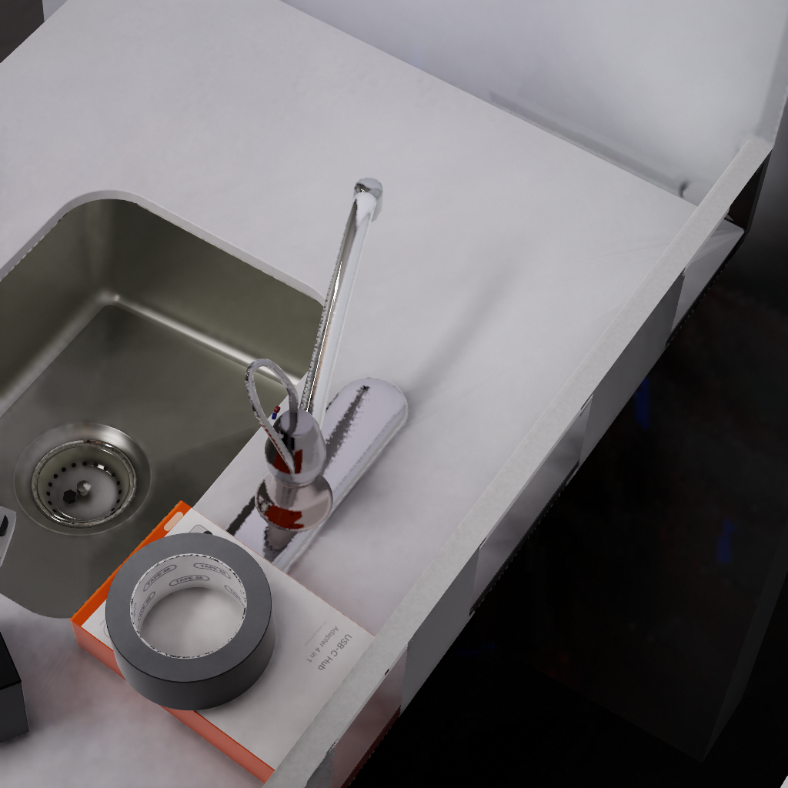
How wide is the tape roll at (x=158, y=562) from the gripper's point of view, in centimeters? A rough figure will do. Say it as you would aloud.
eleven centimetres
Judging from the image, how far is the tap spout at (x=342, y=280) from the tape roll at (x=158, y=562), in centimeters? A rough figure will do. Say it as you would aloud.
twenty-seven centimetres
